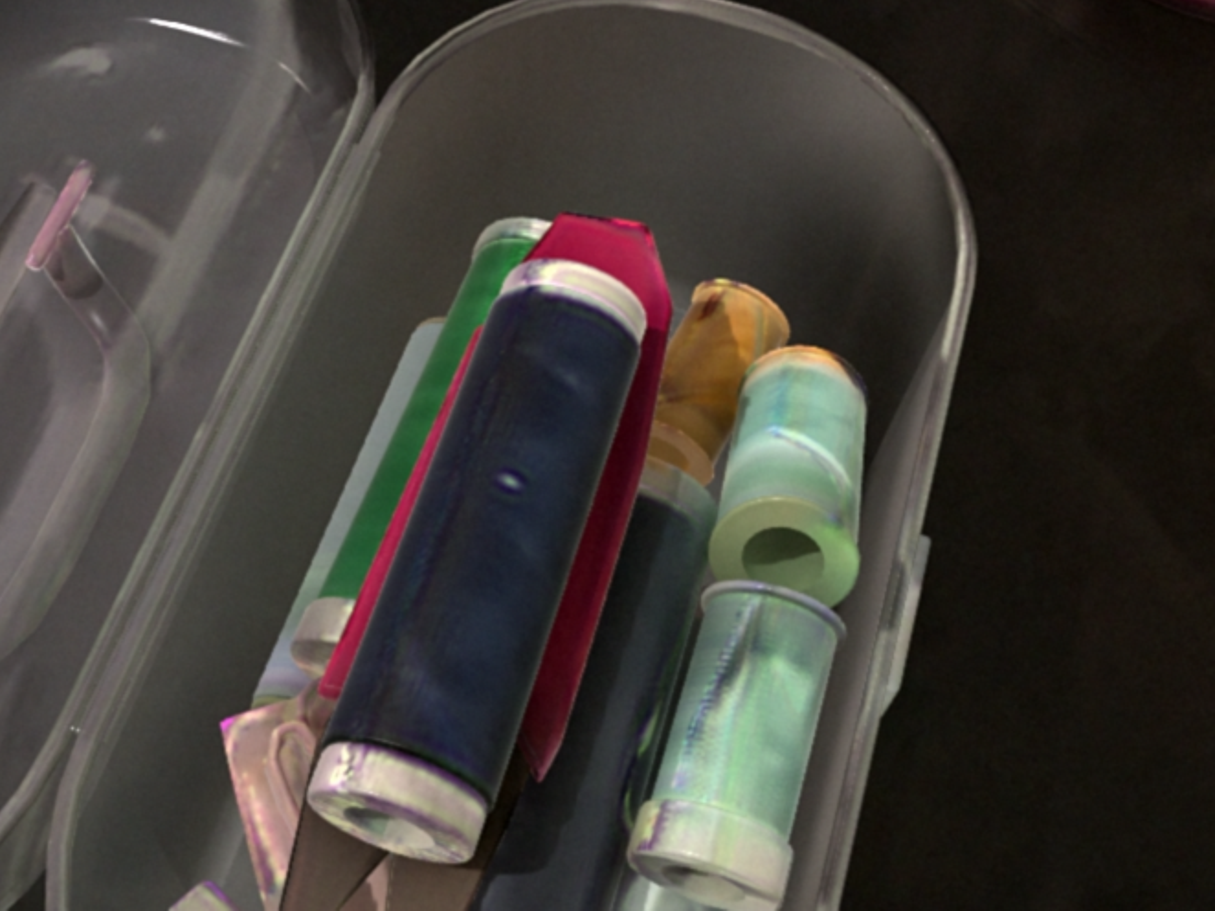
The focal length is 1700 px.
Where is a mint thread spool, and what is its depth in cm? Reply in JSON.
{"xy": [711, 853], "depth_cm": 16.3}
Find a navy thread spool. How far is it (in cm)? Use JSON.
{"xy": [459, 669], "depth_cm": 15.3}
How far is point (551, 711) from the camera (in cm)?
16.7
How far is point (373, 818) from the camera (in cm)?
15.7
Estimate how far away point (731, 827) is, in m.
0.164
